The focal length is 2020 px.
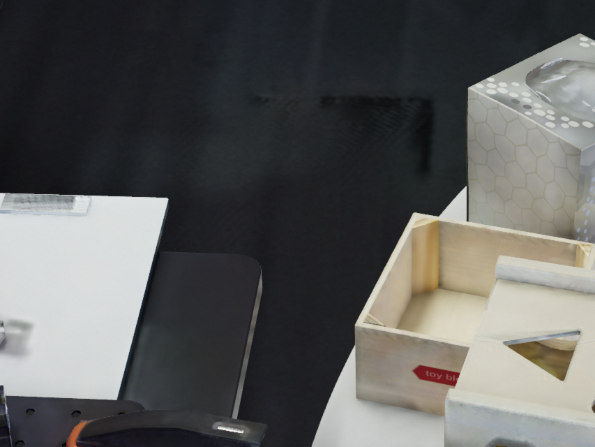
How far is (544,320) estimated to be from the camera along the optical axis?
47.11 inches

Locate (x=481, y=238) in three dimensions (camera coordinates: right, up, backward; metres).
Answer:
(0.127, -0.010, -1.394)

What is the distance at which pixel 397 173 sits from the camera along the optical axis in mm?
2888

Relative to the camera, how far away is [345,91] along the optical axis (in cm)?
307.1

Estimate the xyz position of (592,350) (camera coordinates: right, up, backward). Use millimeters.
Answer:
(171, -74, -1172)

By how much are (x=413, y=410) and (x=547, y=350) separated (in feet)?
0.40

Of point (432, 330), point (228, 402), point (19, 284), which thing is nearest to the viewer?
point (228, 402)

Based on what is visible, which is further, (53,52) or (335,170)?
(53,52)

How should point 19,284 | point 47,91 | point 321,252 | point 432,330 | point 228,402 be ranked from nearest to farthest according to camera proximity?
point 228,402 → point 19,284 → point 432,330 → point 321,252 → point 47,91

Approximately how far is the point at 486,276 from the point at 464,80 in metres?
1.70

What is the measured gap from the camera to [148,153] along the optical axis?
2949mm

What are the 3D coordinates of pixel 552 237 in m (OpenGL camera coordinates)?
(0.174, -0.009, -1.377)

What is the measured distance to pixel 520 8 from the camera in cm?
326.0

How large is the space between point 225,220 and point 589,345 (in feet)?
5.43

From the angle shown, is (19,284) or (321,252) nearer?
(19,284)

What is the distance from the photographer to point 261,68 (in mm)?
3134

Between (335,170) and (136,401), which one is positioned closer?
(136,401)

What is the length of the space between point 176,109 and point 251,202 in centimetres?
27.6

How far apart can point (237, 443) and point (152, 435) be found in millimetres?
47

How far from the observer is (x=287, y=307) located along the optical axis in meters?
2.64

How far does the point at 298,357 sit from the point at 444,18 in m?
0.88

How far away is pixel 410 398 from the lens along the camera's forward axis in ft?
4.35

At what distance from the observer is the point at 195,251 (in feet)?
9.02
